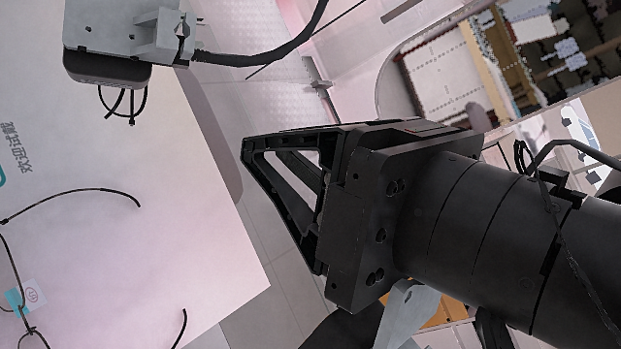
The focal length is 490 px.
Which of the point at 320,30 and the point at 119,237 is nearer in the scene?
the point at 119,237

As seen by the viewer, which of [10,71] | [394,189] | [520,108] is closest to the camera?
[394,189]

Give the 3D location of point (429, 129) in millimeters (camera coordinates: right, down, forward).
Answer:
(52, -20, 215)

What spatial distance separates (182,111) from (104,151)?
12.1cm

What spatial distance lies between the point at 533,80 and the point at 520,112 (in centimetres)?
13.6

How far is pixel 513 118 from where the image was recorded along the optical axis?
205.1 centimetres

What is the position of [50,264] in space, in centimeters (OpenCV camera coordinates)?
(-19.3, 6.7, 36.5)

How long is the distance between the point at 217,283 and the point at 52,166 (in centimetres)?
18.7

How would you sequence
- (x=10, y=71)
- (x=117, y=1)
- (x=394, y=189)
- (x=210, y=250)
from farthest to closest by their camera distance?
(x=210, y=250) > (x=10, y=71) > (x=117, y=1) > (x=394, y=189)

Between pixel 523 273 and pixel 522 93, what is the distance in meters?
2.060

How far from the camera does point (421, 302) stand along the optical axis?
8.71 inches

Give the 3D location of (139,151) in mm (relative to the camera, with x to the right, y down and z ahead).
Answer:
(-165, -22, 470)

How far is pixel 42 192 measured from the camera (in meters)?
0.380

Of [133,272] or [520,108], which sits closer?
[133,272]

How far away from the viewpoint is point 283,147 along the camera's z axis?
0.232 m

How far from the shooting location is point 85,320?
1.212ft

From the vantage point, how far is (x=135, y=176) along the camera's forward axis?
17.92 inches

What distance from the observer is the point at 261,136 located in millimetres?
244

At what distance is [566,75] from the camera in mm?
1935

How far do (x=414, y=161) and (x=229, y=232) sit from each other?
0.368 metres

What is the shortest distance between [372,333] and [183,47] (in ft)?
0.525

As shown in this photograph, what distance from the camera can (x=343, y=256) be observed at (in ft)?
0.599

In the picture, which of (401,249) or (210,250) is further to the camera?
(210,250)
